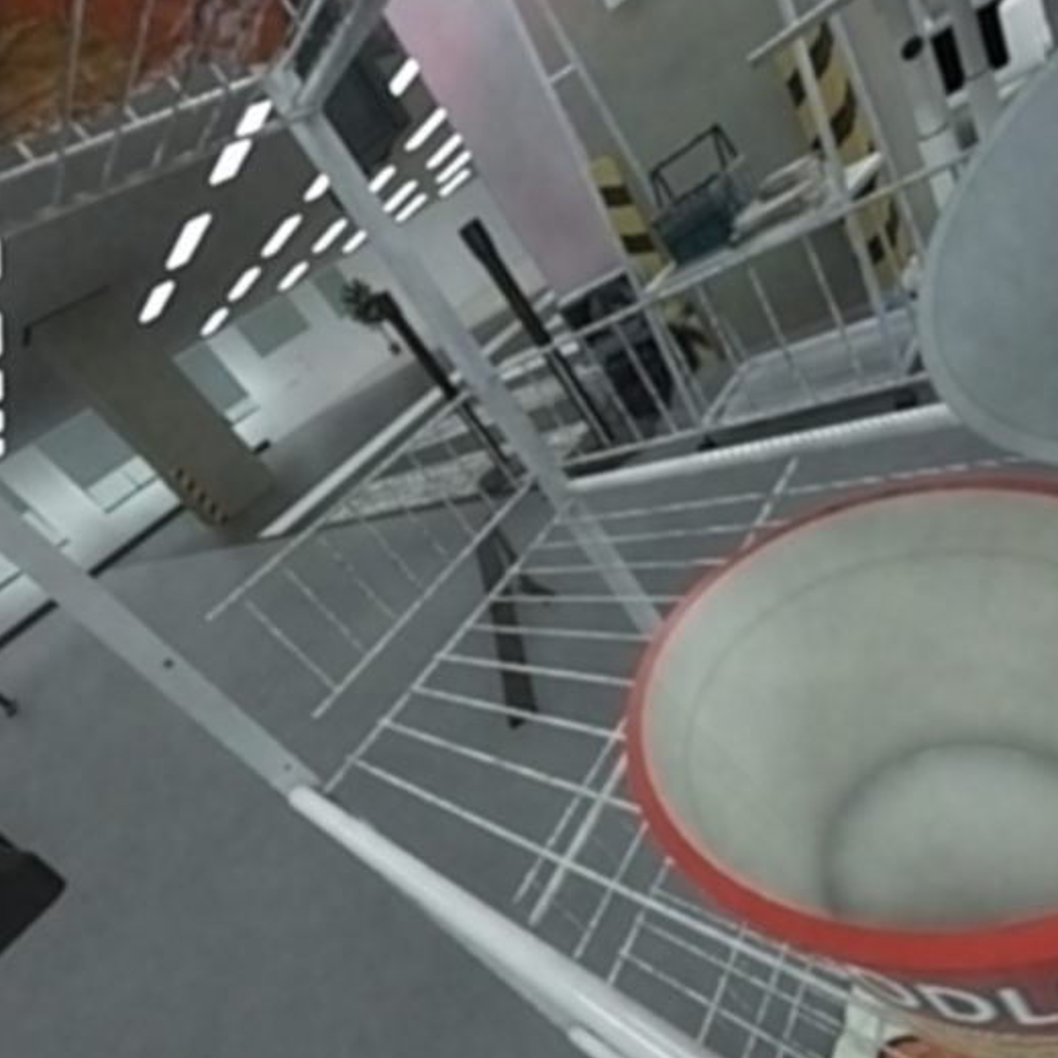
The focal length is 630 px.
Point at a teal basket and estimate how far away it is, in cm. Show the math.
Pixel: (718, 194)
Edges: (656, 229), (745, 165)
Apparent span = sqrt((745 - 656)**2 + (229 - 165)**2) = 110 px
Actual span ~ 25.9 cm
Depth = focal length * actual span / apparent span = 630 * 25.9 / 110 = 148.3 cm
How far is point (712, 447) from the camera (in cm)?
172.0
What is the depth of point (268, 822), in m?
1.504
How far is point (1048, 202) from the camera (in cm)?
12.3
